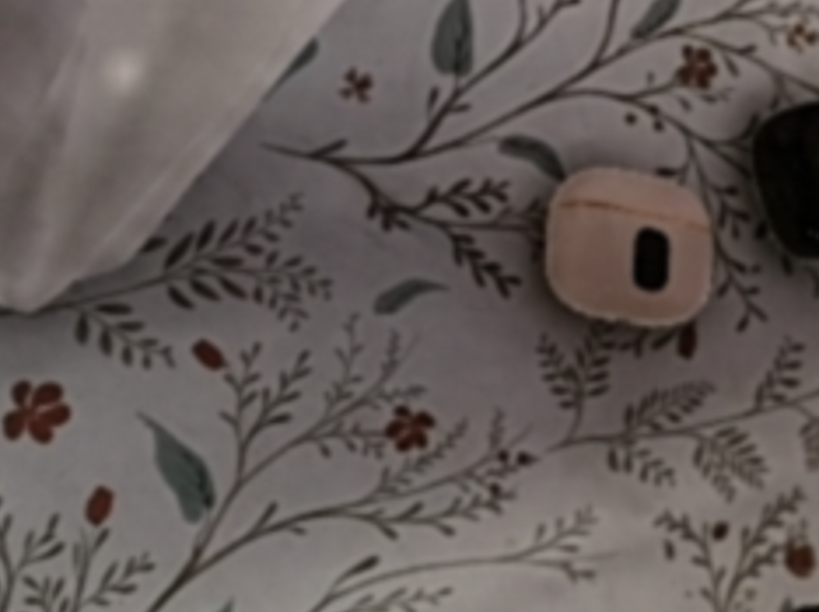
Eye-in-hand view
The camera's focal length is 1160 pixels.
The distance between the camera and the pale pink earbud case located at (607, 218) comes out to 34.1 centimeters.
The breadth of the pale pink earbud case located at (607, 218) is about 5.2 centimeters.
